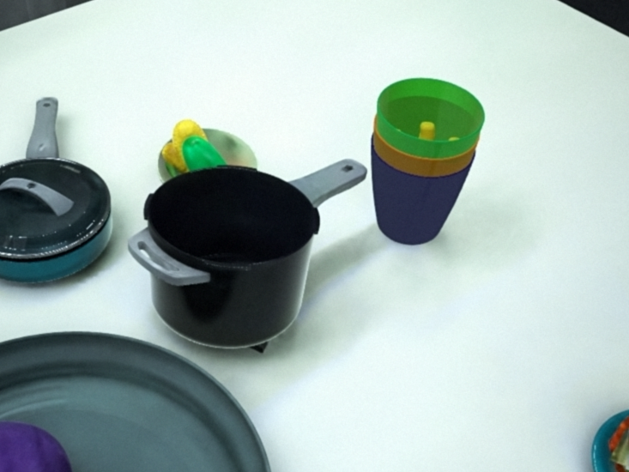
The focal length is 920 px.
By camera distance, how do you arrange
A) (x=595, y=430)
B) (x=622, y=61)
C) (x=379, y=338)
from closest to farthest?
(x=595, y=430)
(x=379, y=338)
(x=622, y=61)

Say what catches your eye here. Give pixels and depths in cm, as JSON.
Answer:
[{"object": "black pot", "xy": [248, 267], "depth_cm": 57.0}, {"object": "orange cup", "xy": [445, 166], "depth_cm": 65.8}, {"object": "cookware", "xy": [38, 199], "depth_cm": 68.2}, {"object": "green cup", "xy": [413, 99], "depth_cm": 70.6}]

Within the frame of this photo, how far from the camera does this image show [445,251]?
728 millimetres

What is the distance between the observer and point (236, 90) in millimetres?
870

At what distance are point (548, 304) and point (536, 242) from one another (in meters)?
0.067

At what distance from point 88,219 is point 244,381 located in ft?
0.567

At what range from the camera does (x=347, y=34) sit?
37.63 inches

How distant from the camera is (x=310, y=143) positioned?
0.818 meters

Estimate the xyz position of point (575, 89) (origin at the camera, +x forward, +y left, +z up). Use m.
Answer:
(0.907, -0.253, 0.142)

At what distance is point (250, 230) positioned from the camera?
687 mm

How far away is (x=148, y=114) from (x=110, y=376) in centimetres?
30.8

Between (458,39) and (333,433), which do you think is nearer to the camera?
(333,433)

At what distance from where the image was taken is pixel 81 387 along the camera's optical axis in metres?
0.599

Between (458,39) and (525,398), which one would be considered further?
(458,39)

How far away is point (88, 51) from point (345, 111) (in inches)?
10.39

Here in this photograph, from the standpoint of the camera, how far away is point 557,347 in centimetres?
66.4

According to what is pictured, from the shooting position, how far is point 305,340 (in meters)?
0.652

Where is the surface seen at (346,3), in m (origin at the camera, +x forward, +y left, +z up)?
(1.002, -0.034, 0.251)
